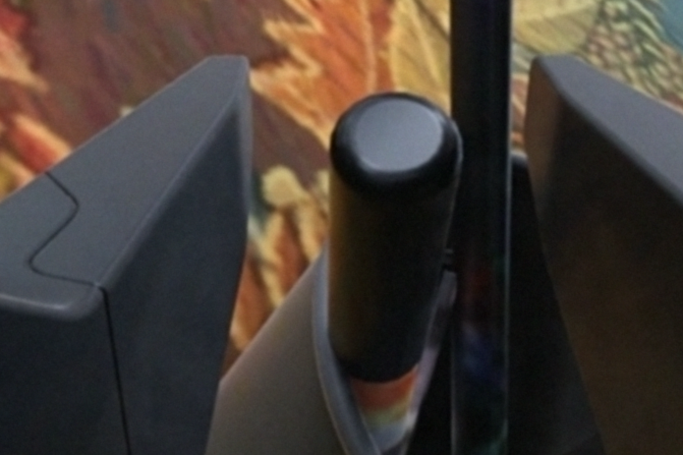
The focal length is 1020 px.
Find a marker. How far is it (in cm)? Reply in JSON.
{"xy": [382, 142], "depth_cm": 10.0}
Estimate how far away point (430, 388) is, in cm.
22.9
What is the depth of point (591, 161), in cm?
8.8
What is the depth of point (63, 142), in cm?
23.8
